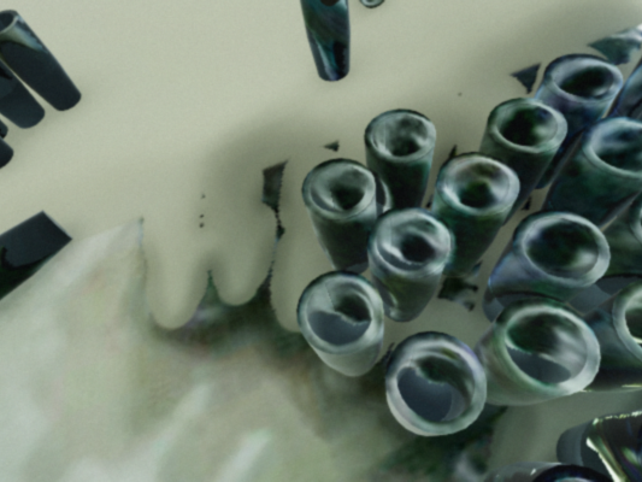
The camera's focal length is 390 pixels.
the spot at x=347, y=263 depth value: 0.150 m.
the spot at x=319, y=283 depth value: 0.111 m.
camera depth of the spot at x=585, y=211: 0.130 m.
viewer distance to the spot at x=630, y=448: 0.085 m.
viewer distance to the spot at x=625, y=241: 0.108 m.
